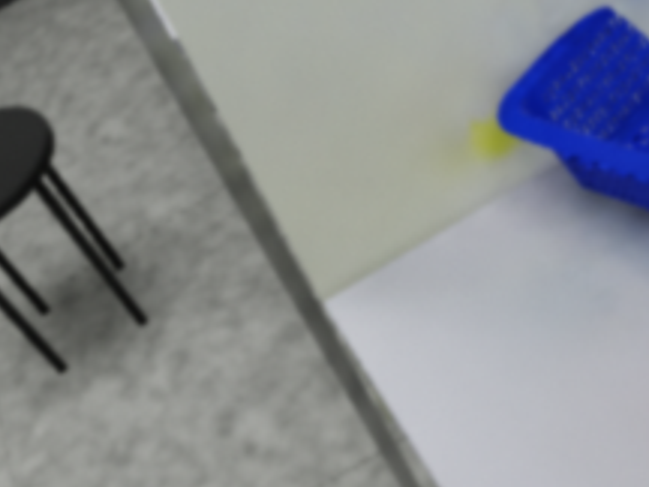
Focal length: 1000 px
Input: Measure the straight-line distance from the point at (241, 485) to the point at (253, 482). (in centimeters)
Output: 2
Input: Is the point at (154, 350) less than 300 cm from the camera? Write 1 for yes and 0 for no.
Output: 1
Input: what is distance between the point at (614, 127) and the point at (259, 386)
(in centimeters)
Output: 106
